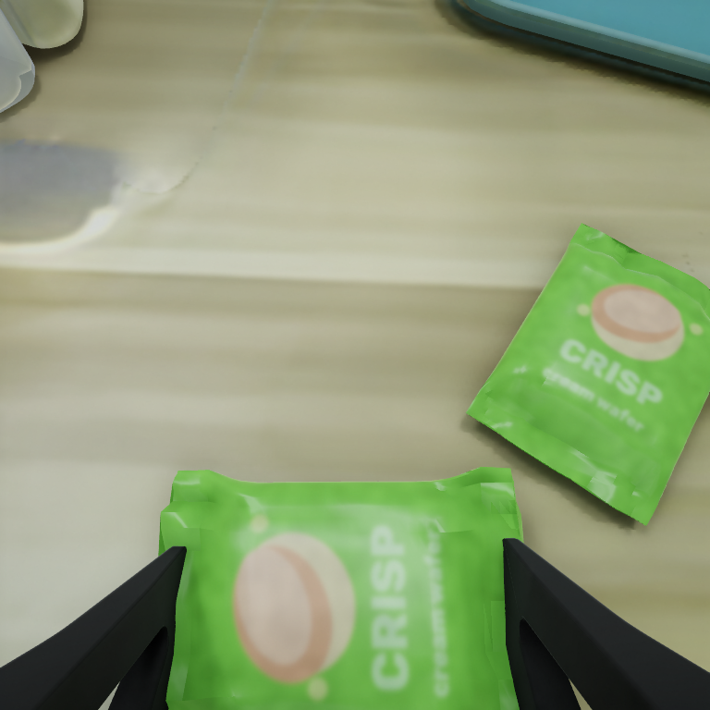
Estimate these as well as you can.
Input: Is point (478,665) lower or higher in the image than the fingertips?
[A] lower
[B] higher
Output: A
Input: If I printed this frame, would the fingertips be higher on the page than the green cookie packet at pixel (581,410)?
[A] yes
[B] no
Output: B
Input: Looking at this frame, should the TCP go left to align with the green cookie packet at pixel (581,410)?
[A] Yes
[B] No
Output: B
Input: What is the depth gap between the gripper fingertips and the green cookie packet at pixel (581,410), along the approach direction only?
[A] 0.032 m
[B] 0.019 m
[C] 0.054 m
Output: A
